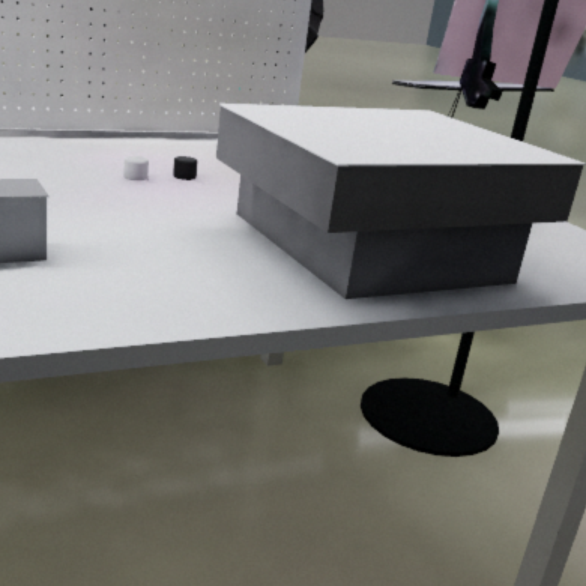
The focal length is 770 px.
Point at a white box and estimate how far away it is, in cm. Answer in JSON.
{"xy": [395, 184], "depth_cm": 81.5}
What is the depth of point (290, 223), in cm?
99.5
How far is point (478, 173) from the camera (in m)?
0.858
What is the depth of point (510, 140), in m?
1.010
